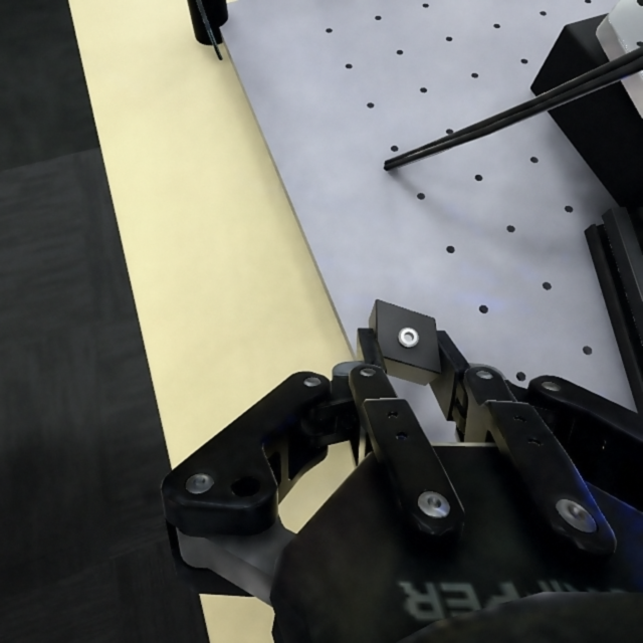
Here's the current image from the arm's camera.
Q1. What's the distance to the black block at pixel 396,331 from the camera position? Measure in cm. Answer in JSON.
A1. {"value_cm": 15.5}

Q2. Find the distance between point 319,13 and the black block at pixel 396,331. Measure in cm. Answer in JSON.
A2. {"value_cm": 29.7}

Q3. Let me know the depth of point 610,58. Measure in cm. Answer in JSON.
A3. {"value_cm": 20.2}

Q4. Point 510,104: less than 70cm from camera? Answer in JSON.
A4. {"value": true}

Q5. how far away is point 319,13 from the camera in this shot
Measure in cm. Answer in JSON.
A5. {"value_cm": 30.9}

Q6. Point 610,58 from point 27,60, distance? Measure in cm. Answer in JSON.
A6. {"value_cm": 190.8}

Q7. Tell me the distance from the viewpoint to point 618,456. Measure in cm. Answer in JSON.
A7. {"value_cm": 10.1}

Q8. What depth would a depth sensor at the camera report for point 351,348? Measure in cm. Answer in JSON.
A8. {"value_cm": 21.7}

